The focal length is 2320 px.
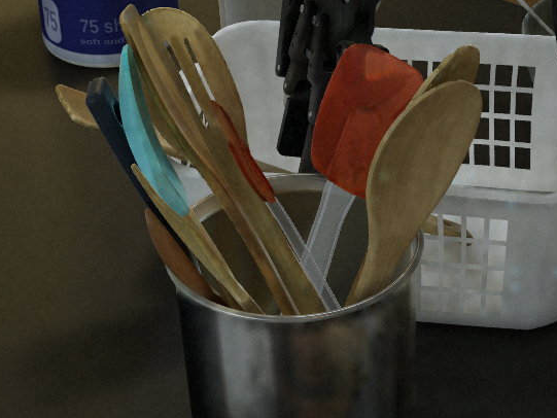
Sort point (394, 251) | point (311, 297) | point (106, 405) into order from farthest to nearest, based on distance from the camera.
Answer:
1. point (106, 405)
2. point (311, 297)
3. point (394, 251)

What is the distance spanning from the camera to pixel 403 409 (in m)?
1.314

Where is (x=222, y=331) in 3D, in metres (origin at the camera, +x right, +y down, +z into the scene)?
(-0.030, 0.066, 1.259)

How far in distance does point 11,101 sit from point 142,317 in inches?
12.15

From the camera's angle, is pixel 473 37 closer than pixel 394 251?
No

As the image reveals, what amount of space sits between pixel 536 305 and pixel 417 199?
24.6cm

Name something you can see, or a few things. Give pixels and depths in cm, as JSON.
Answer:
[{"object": "wooden utensil", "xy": [431, 143], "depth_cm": 122.6}, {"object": "small red scraper", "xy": [249, 171], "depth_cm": 128.4}, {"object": "wooden spatula", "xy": [175, 114], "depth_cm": 129.1}]

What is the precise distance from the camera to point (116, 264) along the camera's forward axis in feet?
5.130

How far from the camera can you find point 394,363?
50.71 inches

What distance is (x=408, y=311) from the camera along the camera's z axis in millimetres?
1286

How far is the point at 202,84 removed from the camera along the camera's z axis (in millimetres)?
1332

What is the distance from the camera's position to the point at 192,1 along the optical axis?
1870 mm

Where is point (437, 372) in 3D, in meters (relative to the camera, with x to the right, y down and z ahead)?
(0.099, 0.101, 1.445)

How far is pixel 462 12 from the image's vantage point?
5.999 feet

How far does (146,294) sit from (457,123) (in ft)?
1.222

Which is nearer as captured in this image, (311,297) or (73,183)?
(311,297)

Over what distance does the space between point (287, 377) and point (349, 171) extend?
0.135m

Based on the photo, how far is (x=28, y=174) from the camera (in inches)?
65.56
